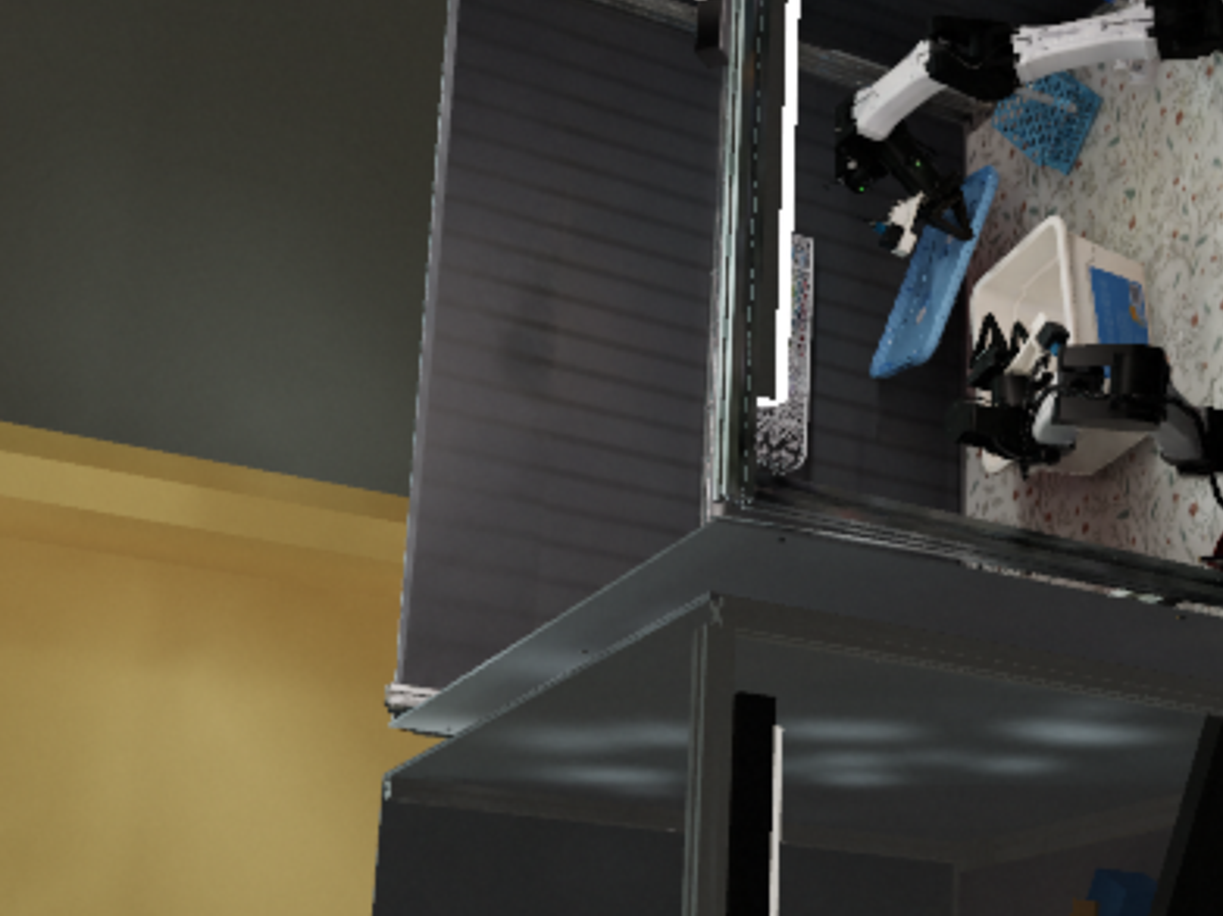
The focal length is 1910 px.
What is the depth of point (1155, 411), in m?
2.21
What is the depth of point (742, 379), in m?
1.81
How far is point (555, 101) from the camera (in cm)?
300.4
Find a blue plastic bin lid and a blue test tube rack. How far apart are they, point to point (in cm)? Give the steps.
Blue plastic bin lid: pixel (930, 257), depth: about 310.4 cm
Blue test tube rack: pixel (1058, 123), depth: about 298.1 cm
Offset across the image: about 26.5 cm
Depth offset = 310.4 - 298.1 = 12.3 cm
Total distance = sqrt(offset across the image^2 + depth offset^2) = sqrt(26.5^2 + 12.3^2) = 29.2 cm
